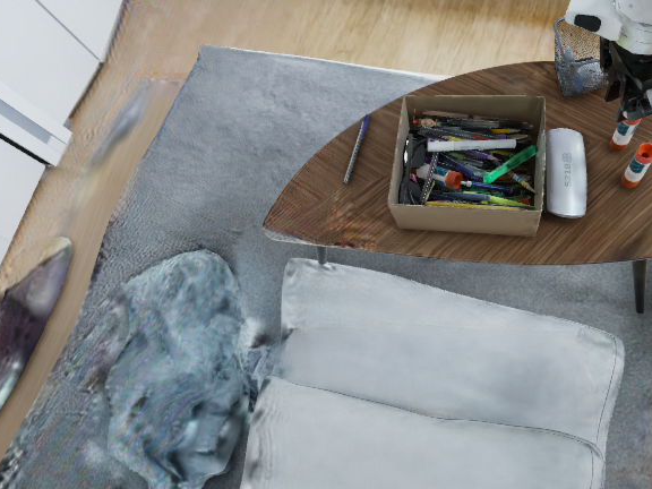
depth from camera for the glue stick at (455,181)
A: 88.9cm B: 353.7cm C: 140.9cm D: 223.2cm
A
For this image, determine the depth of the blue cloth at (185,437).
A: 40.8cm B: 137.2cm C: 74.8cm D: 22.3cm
B
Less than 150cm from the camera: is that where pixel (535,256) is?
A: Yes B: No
A
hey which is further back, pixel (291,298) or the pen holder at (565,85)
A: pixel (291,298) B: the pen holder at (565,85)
A
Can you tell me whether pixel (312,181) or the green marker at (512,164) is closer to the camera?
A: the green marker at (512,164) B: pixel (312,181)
A
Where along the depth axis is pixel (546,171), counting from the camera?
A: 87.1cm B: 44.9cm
A
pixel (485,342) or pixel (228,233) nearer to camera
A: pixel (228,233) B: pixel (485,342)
B
